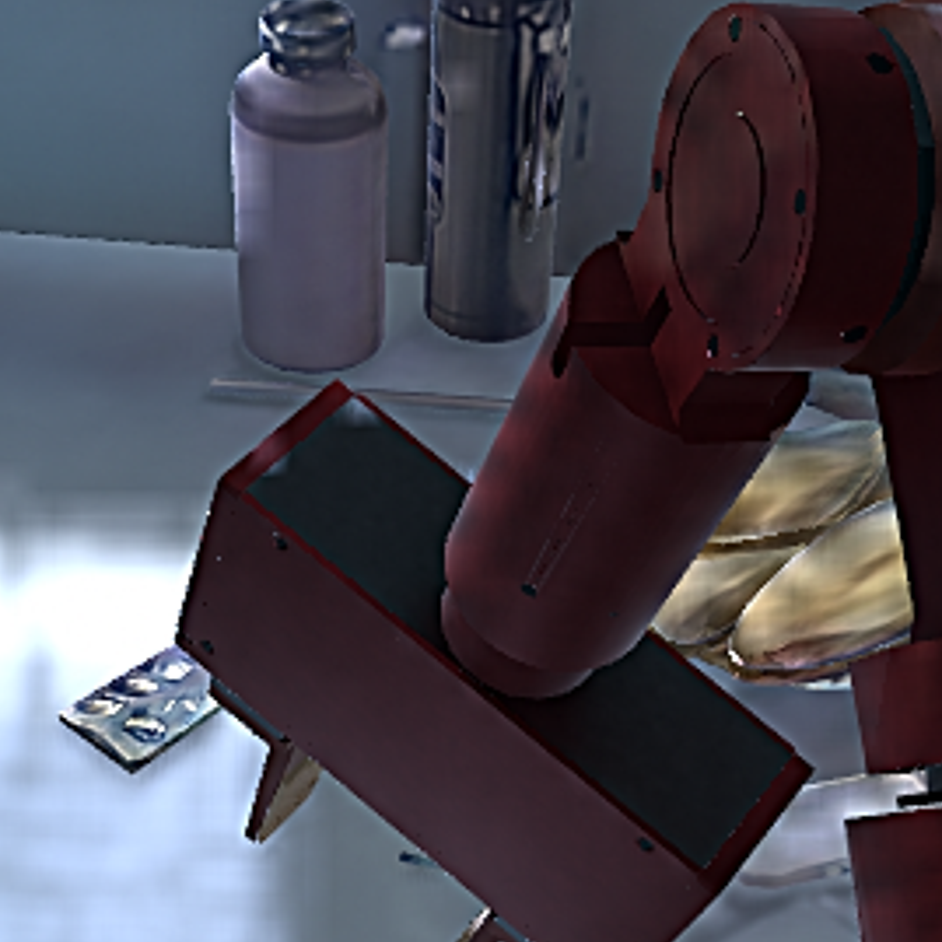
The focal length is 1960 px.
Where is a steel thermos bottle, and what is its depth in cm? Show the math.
Pixel: (485, 187)
Edges: (431, 105), (563, 115)
Size in pixels = √((563 − 431)² + (115 − 105)²) = 132 px
Real size ≈ 6.6 cm
Distance from the camera = focal length × real size ÷ size in pixels = 1960 × 6.6 ÷ 132 = 98.0 cm
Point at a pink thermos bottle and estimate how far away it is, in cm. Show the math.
Pixel: (288, 313)
Edges: (234, 185), (385, 185)
Size in pixels = 385 − 234 = 151 px
Real size ≈ 7.4 cm
Distance from the camera = focal length × real size ÷ size in pixels = 1960 × 7.4 ÷ 151 = 96.1 cm
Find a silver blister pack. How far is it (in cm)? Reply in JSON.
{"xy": [134, 726], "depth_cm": 82.7}
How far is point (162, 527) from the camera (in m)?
0.933
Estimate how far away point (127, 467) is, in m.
0.964
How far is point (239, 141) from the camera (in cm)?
95.4
